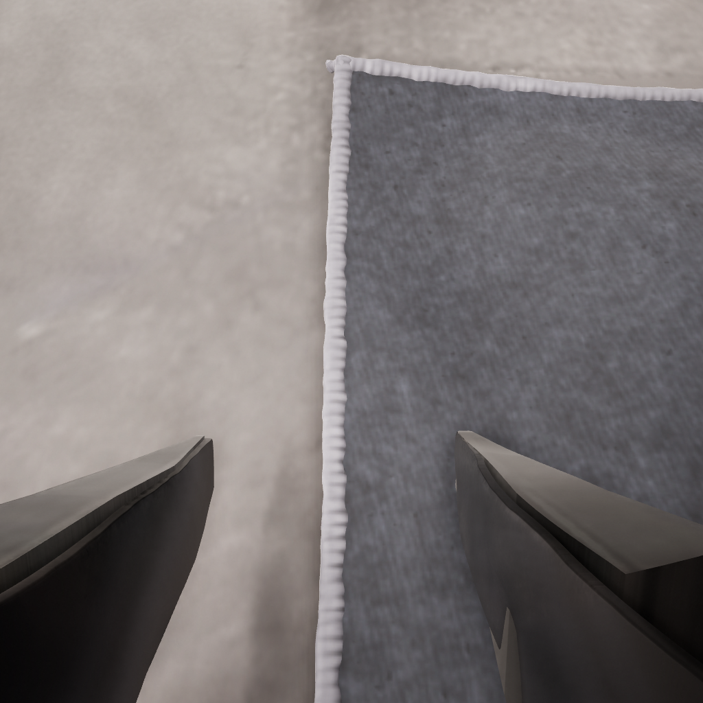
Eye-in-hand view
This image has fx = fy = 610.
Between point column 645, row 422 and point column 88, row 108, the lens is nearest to point column 645, row 422.
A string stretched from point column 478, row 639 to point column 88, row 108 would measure 18 centimeters.
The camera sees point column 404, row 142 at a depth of 17 centimeters.
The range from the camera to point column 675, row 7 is 20 centimeters.
